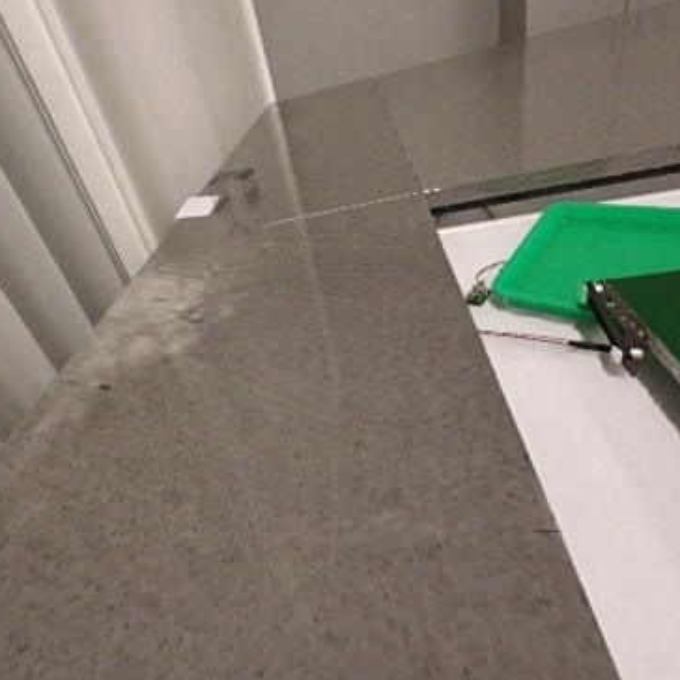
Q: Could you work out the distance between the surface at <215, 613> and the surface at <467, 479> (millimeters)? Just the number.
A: 217
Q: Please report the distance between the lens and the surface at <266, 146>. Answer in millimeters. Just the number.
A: 1414
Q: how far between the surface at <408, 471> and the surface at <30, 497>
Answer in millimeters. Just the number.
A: 377
